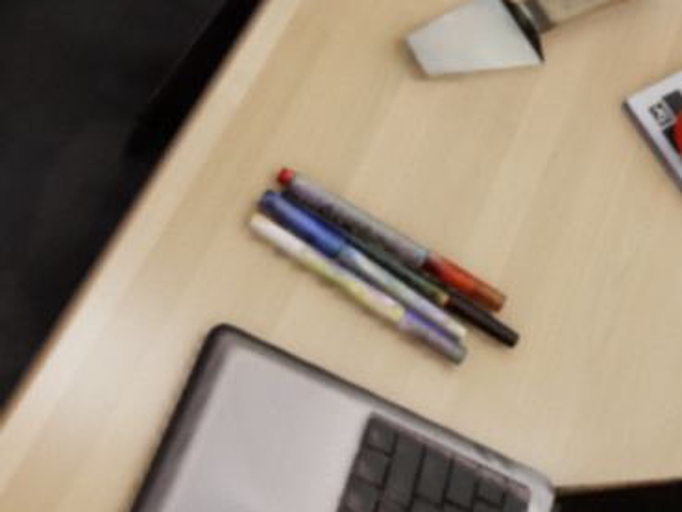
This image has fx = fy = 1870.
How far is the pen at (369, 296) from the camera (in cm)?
105.5
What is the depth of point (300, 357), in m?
1.009
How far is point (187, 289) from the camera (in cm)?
99.4
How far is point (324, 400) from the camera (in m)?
0.990
